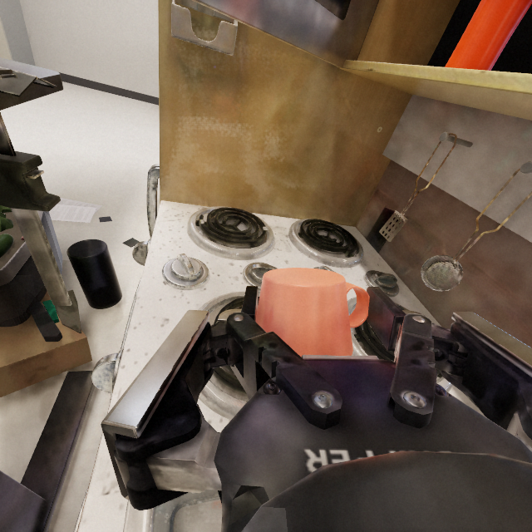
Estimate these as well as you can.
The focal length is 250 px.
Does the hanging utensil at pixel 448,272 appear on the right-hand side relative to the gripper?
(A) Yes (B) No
(A) Yes
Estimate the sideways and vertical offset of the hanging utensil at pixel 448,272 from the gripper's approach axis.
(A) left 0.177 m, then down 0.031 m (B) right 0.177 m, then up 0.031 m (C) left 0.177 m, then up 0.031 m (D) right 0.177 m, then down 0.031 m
(D) right 0.177 m, then down 0.031 m
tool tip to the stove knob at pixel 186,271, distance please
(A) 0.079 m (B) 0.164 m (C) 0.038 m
(B) 0.164 m
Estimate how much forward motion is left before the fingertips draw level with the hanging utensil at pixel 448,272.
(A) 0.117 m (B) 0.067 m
(A) 0.117 m
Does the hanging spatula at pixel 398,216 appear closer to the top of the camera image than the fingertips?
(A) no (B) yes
(B) yes
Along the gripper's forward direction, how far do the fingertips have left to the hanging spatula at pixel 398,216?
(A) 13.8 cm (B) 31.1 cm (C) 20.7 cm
(C) 20.7 cm
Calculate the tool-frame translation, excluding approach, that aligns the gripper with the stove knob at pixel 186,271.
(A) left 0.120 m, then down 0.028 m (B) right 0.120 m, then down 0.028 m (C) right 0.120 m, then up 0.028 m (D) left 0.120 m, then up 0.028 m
(A) left 0.120 m, then down 0.028 m
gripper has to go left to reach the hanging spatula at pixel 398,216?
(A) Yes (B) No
(B) No
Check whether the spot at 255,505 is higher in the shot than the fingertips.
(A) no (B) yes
(A) no
